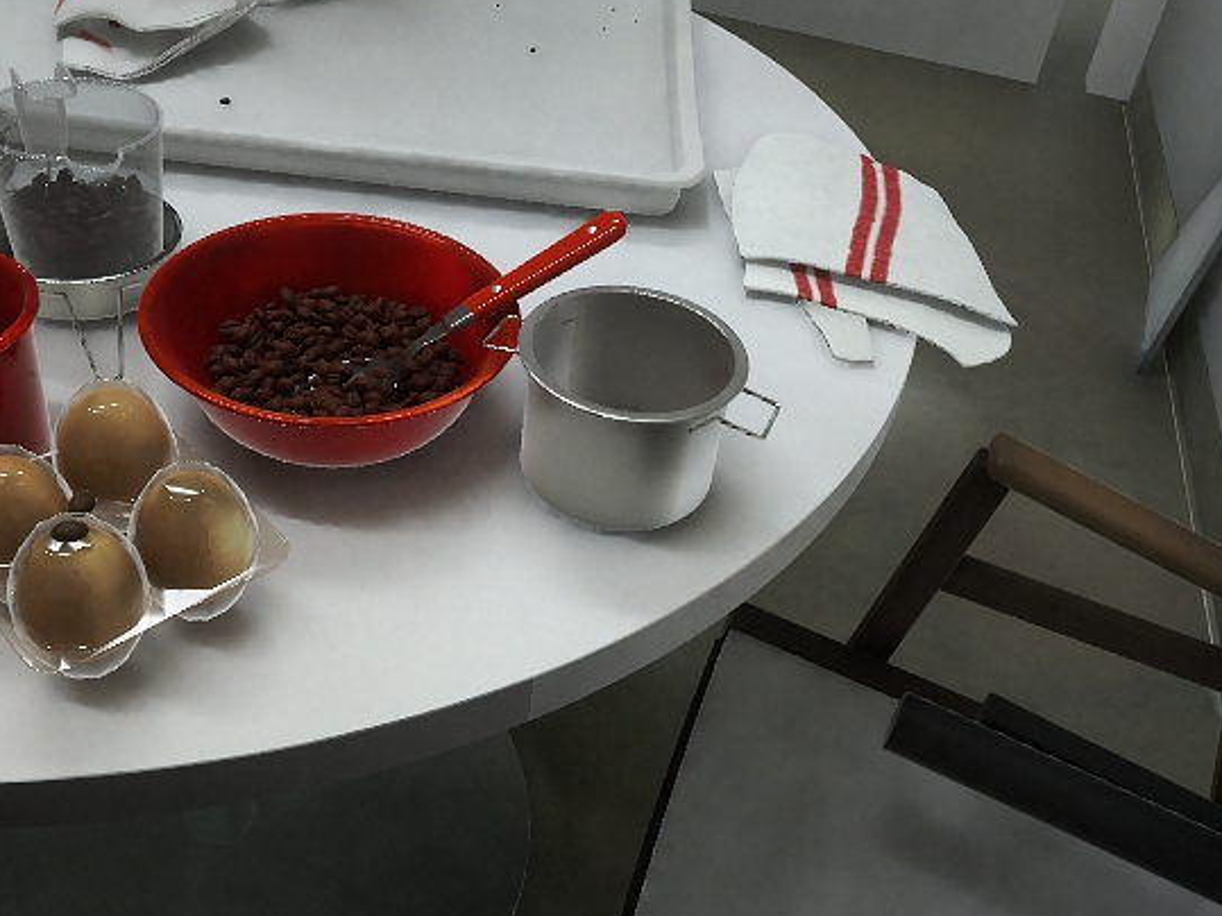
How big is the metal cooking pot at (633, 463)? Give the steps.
True span ~ 11.1 cm
Edge pixels: (588, 288), (683, 516)
Span in pixels = sqrt((683 - 588)**2 + (516 - 288)**2) = 247 px
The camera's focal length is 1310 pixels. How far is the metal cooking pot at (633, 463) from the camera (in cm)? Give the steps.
Distance = focal length * true span / span in pixels = 1310 * 11.1 / 247 = 58.9 cm
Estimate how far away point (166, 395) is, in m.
0.602
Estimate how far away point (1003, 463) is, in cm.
81.9
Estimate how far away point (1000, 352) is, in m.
0.727
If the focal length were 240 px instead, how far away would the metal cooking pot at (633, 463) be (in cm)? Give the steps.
Distance = focal length * true span / span in pixels = 240 * 11.1 / 247 = 10.8 cm
